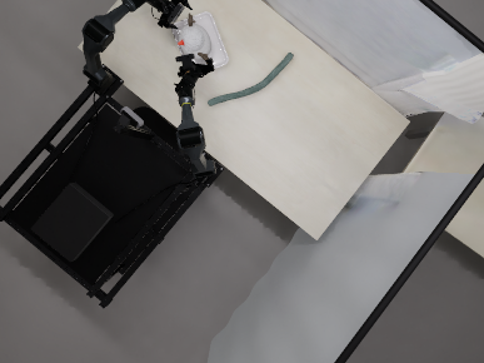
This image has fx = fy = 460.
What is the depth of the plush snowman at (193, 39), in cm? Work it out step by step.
Actual span ≈ 16.4 cm
Endpoints: (182, 27), (207, 55)
Span in the image = sqrt((207 - 182)^2 + (55 - 27)^2) = 38 px
Distance = focal length * actual span / span in the image = 460 * 16.4 / 38 = 198.5 cm
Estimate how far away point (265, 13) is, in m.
2.171
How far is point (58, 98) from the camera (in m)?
2.843
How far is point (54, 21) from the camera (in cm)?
285.9
